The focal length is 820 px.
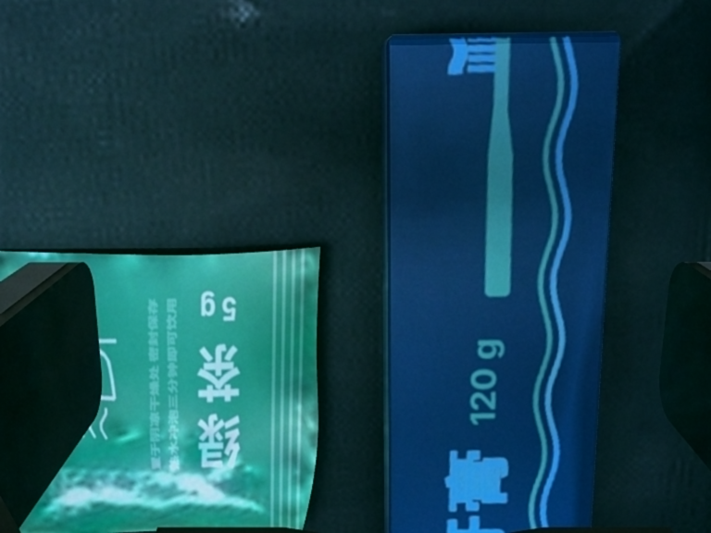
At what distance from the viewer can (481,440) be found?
206mm

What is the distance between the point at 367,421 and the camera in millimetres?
250

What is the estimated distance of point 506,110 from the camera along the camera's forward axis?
186mm

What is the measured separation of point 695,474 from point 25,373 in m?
0.222

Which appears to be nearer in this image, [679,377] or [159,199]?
[679,377]

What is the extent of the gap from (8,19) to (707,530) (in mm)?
254

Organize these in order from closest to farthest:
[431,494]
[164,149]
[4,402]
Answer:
[4,402]
[431,494]
[164,149]

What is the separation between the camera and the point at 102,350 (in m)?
0.236

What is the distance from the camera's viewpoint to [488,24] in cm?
22.1

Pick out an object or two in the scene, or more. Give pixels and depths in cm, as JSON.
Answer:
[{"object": "dark blue box", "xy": [476, 259], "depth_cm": 19.5}]

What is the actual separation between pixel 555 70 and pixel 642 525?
15.1cm

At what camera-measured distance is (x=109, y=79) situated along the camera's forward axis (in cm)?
22.5

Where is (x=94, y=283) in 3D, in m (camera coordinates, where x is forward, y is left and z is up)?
(0.233, 0.074, -0.005)

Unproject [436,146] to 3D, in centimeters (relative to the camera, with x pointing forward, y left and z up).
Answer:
(18.8, -1.9, 2.7)

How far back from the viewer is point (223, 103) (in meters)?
0.227

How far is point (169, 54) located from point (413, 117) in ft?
0.253

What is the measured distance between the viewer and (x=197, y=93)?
0.226 metres

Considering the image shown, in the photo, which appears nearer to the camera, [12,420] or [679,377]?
[12,420]
